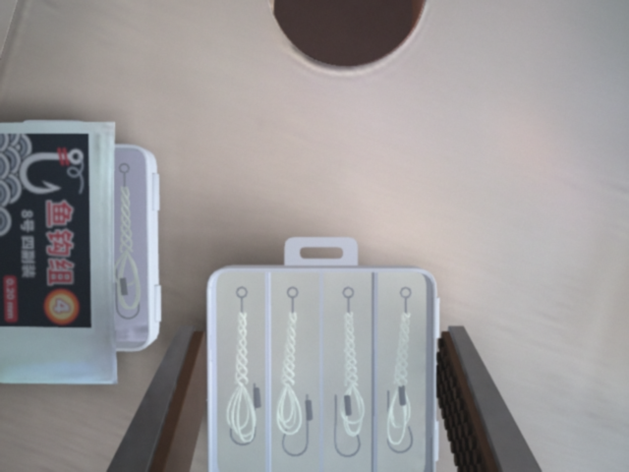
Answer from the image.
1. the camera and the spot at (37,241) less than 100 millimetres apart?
no
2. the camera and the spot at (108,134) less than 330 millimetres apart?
yes
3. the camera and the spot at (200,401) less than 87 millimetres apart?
no
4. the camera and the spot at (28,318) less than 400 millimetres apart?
yes
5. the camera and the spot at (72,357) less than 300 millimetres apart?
yes
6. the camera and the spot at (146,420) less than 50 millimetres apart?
no
